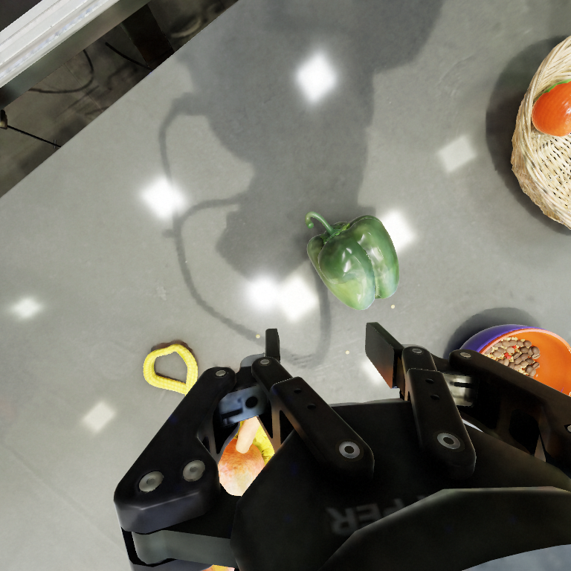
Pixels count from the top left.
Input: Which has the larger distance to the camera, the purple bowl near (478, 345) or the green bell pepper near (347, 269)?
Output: When the purple bowl near (478, 345) and the green bell pepper near (347, 269) are compared by camera distance, the farther is the purple bowl.
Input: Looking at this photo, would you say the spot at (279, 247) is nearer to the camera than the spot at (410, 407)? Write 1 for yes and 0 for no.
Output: 0
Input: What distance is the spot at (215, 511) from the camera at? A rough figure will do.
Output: The photo places the spot at (215, 511) at a depth of 0.07 meters.
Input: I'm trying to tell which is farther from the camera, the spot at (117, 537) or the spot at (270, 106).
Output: Out of the spot at (117, 537) and the spot at (270, 106), the one further from the camera is the spot at (117, 537).
